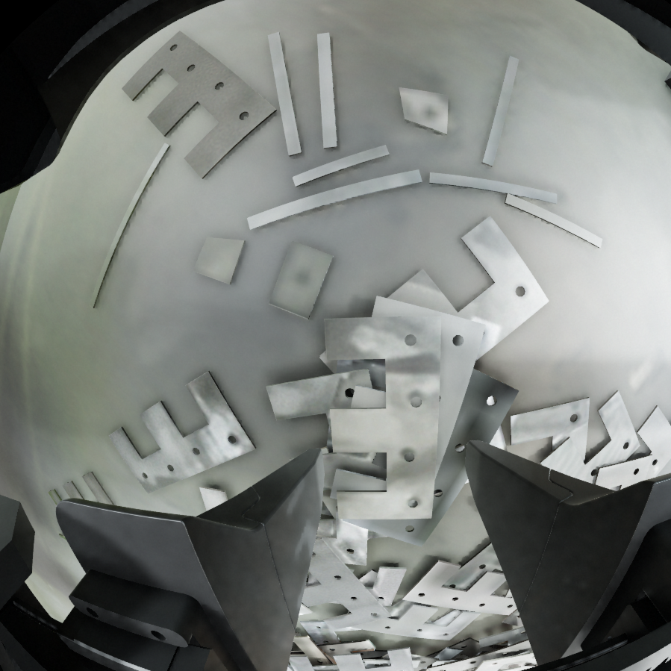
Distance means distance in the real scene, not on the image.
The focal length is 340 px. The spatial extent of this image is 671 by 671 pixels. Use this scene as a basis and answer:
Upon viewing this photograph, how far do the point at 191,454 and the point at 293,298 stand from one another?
111 mm

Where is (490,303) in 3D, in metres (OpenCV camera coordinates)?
(0.069, -0.016, 0.142)

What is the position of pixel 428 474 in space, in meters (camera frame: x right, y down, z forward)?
(0.044, 0.065, 0.146)

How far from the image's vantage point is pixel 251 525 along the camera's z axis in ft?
0.172

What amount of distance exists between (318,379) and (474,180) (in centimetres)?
11.5

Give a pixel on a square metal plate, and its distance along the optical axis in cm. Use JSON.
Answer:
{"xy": [219, 250], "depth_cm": 15.3}

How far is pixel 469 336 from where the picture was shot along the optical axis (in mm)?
137

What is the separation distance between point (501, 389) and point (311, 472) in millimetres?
100

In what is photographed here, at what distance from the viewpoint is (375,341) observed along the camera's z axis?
14.1cm

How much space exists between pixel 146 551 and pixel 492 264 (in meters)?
0.154

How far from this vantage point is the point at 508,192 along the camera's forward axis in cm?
13.1

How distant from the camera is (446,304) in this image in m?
0.145

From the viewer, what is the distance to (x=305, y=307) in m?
0.153

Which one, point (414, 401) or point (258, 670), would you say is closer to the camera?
point (258, 670)

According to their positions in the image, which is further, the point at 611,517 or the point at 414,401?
the point at 414,401

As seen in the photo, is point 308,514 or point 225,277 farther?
point 225,277

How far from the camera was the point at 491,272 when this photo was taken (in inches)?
5.47

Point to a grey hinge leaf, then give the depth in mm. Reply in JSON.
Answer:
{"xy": [398, 433], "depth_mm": 145}

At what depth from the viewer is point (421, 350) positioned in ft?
0.455
